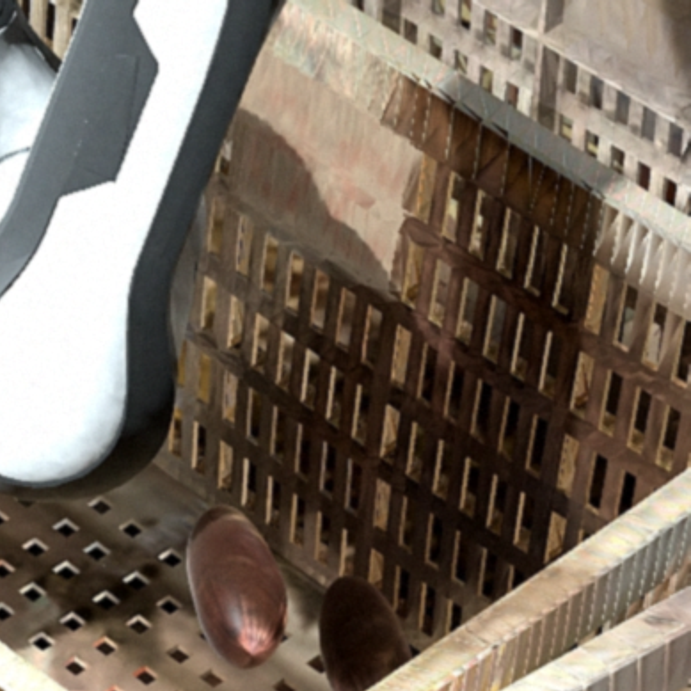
Q: check: width of the unpeeled sweet potato seen at (244, 597) < 0.02m?
A) Yes
B) No
A: B
Q: the depth at the unpeeled sweet potato seen at (244, 597)?
A) 4.1m
B) 2.2m
A: B
